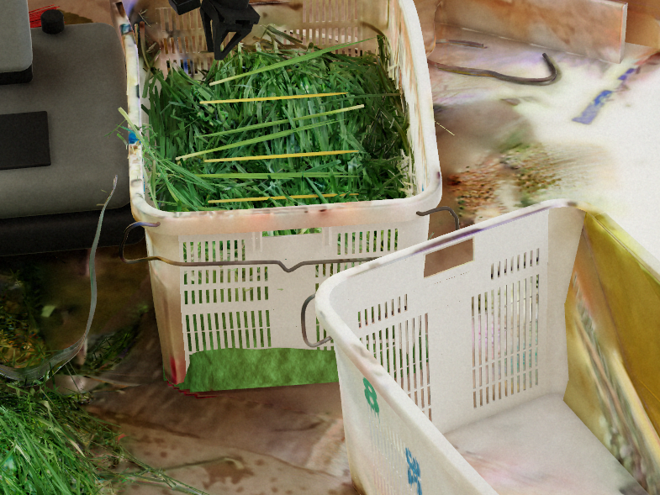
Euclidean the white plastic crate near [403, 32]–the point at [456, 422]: 2 feet
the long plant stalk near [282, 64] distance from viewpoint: 15 feet
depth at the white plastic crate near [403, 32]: 15 feet
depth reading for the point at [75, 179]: 15 feet
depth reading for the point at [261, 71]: 15 feet
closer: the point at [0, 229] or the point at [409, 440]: the point at [409, 440]
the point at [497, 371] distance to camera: 14 feet
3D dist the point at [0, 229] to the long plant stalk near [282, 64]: 2 feet
